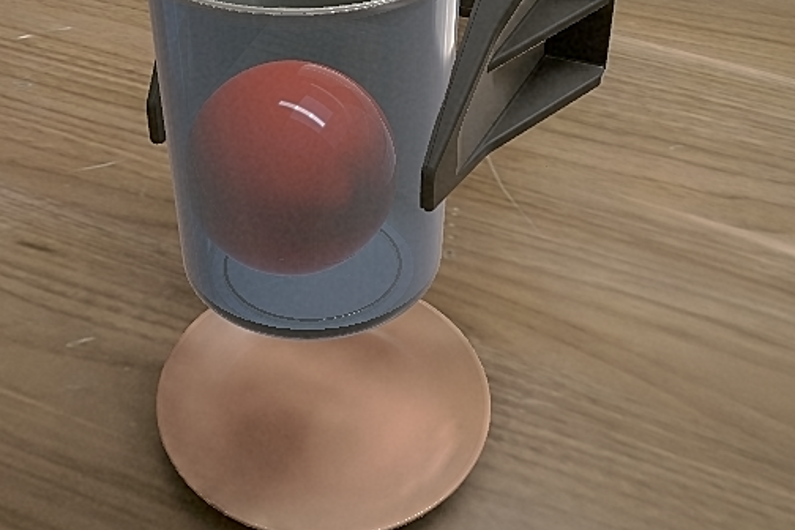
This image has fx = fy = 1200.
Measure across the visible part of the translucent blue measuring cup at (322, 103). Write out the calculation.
True size ≈ 6.6 cm
Opposite edges: (165, 129), (449, 82)
Size in pixels = √((449 − 165)² + (129 − 82)²) = 288 px
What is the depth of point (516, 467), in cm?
35.6
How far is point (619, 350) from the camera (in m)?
0.392
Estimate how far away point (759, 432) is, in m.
0.368
